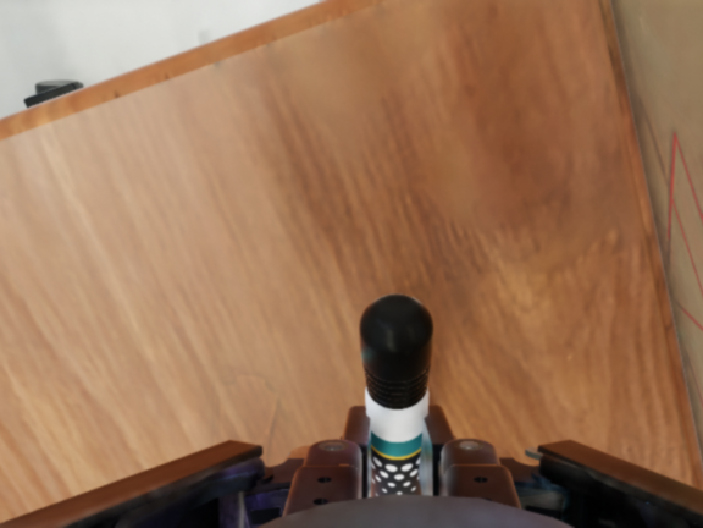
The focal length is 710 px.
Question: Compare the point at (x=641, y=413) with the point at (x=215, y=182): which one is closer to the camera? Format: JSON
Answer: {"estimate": "point at (x=215, y=182)"}

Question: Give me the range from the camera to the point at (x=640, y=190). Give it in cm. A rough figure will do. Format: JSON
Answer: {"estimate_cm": 22}

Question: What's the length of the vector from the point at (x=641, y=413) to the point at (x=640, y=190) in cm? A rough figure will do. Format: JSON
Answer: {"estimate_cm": 9}

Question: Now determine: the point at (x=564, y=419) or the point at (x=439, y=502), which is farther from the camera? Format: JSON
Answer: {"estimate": "point at (x=564, y=419)"}

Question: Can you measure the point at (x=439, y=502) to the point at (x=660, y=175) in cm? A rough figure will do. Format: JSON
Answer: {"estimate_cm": 19}

